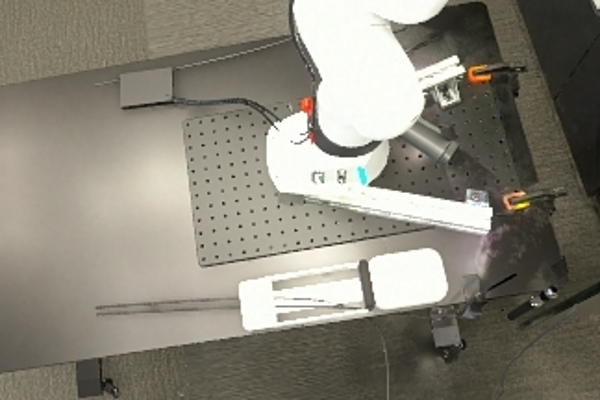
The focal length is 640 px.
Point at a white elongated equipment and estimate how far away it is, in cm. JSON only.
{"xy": [421, 278], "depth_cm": 107.9}
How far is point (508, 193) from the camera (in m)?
1.16
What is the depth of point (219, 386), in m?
1.86
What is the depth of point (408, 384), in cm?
180.7
